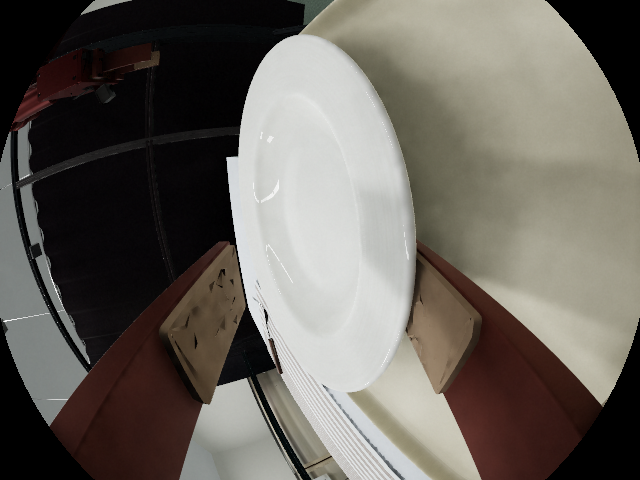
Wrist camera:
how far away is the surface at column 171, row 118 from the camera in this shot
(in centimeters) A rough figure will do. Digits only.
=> 104
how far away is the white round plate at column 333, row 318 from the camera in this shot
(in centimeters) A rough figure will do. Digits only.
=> 13
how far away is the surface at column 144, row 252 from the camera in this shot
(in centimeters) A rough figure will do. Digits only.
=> 116
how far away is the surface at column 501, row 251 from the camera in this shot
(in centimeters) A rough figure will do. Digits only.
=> 6
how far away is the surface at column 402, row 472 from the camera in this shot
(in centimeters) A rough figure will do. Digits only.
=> 12
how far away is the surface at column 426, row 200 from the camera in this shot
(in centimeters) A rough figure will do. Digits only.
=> 8
